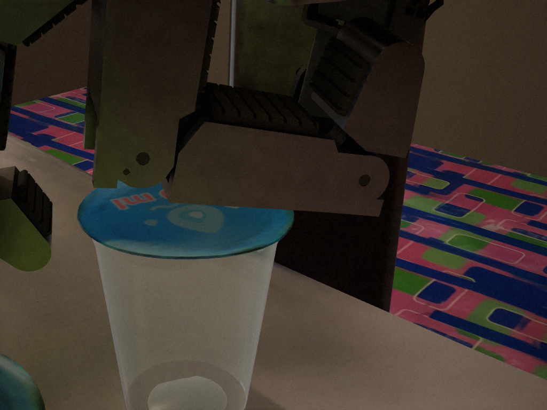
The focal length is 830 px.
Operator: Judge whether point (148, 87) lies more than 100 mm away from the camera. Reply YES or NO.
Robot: YES
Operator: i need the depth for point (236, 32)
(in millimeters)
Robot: Depth: 596 mm.
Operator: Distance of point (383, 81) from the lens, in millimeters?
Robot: Point (383, 81) sits about 183 mm away.
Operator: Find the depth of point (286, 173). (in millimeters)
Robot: I'd say 185 mm.
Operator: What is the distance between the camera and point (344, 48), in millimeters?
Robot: It's about 189 mm away.
